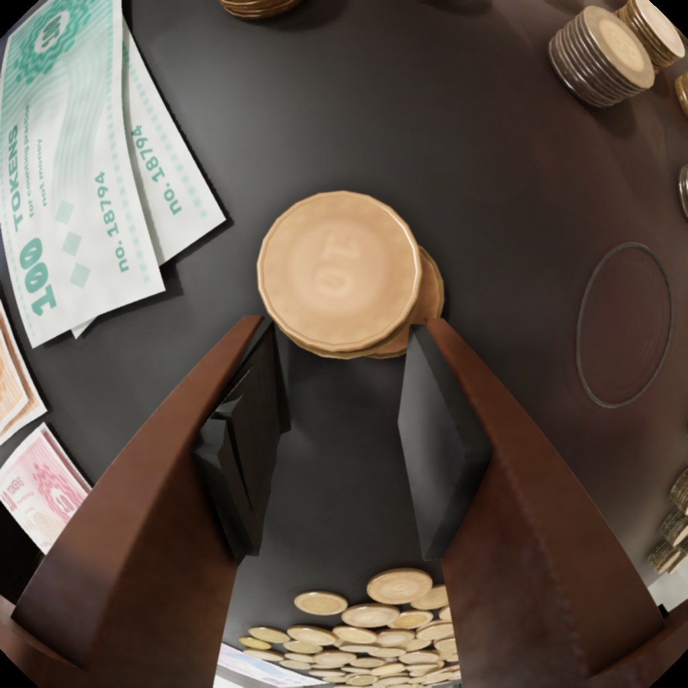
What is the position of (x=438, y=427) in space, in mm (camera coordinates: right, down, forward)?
(13, 11, 40)

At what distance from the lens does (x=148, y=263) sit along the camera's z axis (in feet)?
0.219

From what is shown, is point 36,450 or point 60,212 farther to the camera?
point 36,450

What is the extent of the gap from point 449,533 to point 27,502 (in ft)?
0.710

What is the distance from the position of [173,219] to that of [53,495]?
0.471 ft

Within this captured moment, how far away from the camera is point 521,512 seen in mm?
22

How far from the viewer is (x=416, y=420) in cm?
5.3

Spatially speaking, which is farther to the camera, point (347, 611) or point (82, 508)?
point (347, 611)

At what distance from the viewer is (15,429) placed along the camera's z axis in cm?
8.8

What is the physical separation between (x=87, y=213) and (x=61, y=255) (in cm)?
1.7

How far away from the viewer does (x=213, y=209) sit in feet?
0.217

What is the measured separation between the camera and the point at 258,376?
48 mm

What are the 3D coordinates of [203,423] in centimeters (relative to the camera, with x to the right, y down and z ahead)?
(-1.6, 0.9, 3.3)

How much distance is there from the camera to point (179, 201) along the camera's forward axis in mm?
65

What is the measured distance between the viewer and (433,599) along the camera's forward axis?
0.108m

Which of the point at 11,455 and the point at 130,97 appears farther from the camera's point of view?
the point at 11,455

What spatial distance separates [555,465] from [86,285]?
10.8cm

